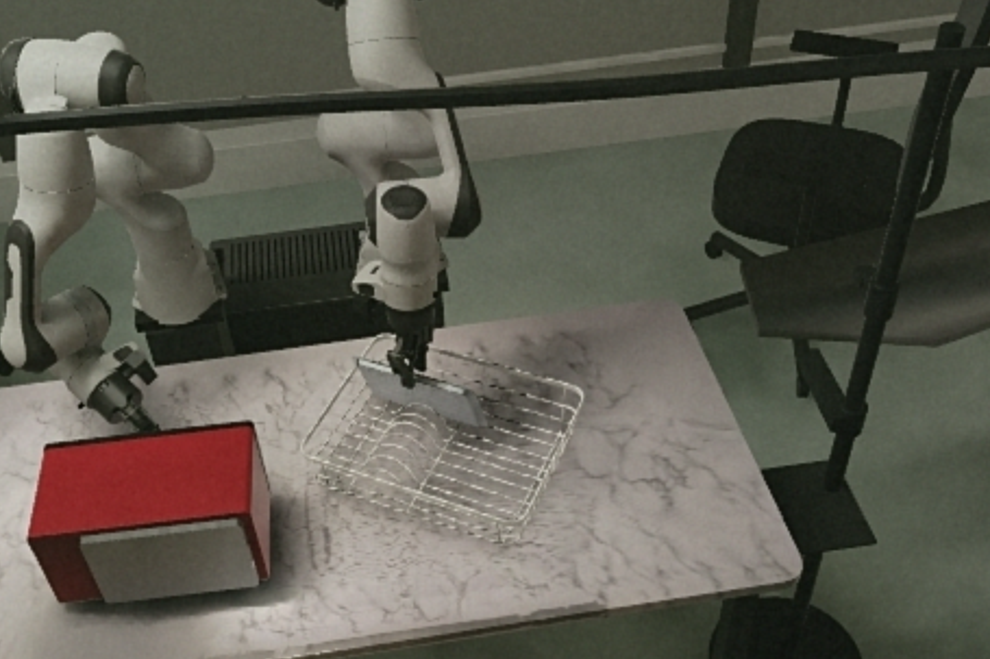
How wide is the red oven @ <188, 514>?
1: 25 centimetres
2: 122 centimetres
3: 267 centimetres
4: 55 centimetres
1
Measure the red oven @ <188, 514> for me, longest side.
1: 55 centimetres
2: 36 centimetres
2
